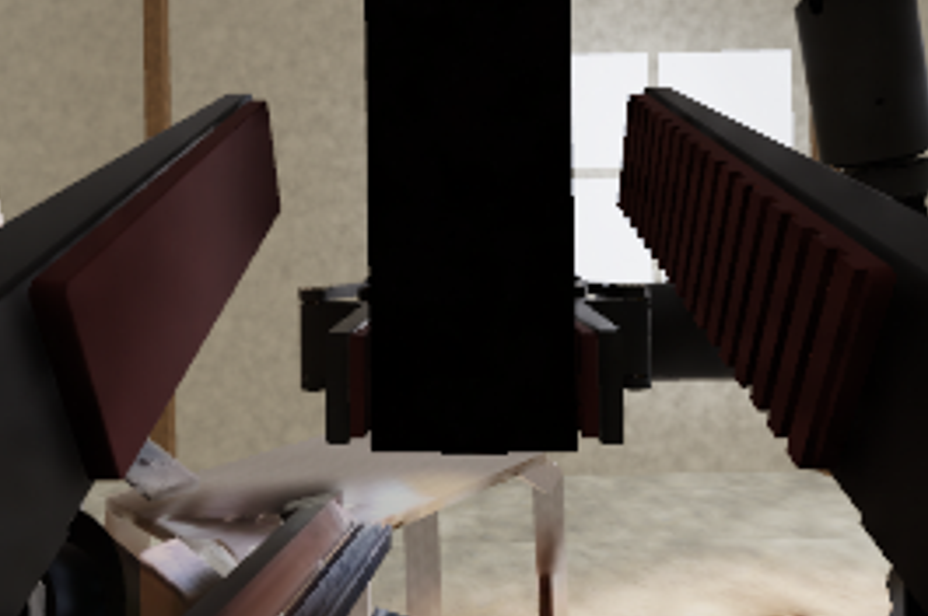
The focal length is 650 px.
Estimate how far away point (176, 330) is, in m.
0.074
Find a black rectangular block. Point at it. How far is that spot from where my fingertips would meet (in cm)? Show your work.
Where the fingertips would meet: at (447, 146), depth ≈ 12.3 cm
Black rectangular block: at (506, 162), depth ≈ 14.1 cm
Ahead = object depth - fingertip depth = 14.1 - 12.3 = 1.8 cm
Right of the fingertips ≈ 1.3 cm
Down from the fingertips ≈ 0.1 cm
Straight-line distance = √(ahead² + right² + down²) = √(1.8² + 1.3² + 0.1²) = 2.2 cm
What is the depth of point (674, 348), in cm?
43.6
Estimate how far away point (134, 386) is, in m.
0.064
